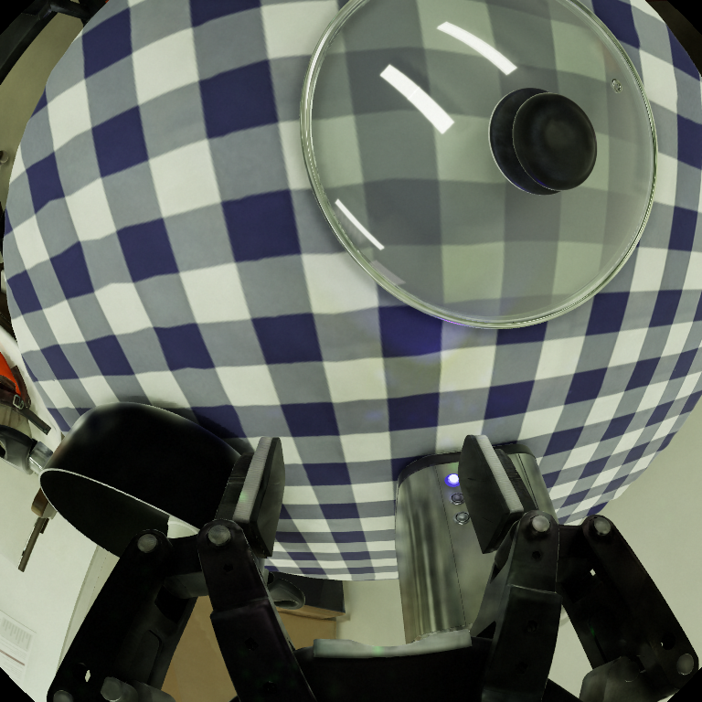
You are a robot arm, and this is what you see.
How far is the spot at [660, 277] from me, looking through this camera? Answer in inches.
=> 7.4
How much distance separates the camera from the clear glass pot lid at [480, 211]? Answer in inches.
=> 5.9
is the camera less than 5 inches away from the spot at [313, 231]
=> No
In this picture, how far from the camera is the spot at [217, 50]? Answer in inches.
=> 4.7
depth from camera for the spot at [579, 178]
Answer in inches.
=> 4.5
From where this photo was taken, how far away is the spot at [116, 129]? Answer in inches.
=> 5.4
At what distance from the camera does the spot at [495, 467] appear? Answer in inches.
=> 3.4
